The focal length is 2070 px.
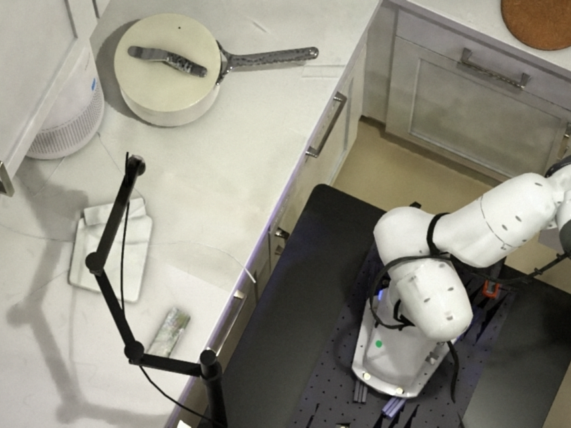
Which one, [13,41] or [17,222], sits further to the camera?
[17,222]

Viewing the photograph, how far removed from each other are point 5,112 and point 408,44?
131.0 cm

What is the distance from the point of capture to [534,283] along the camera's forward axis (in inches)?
160.28

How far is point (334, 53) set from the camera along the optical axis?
4.066m

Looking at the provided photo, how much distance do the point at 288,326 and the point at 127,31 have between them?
0.653m

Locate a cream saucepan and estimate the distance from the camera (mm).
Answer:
(274, 57), 3940 mm

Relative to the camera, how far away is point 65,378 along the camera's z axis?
3865mm

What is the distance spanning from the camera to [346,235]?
13.445ft

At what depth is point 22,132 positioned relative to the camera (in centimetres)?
339.0

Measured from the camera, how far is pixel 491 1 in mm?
4098

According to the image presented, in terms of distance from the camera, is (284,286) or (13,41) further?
(284,286)

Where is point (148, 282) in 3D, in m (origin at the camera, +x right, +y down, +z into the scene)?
(-0.259, 0.130, 3.922)

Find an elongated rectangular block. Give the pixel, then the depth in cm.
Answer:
[176,322], 387.7 cm

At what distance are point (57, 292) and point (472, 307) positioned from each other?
2.634 ft

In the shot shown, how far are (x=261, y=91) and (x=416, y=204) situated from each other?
37.6 cm

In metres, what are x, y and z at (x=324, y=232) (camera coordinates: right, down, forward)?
(0.077, 0.036, 4.099)

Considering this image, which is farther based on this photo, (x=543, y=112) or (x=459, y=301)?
(x=543, y=112)

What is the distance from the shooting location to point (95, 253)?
140.27 inches

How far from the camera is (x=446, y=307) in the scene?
11.846 ft
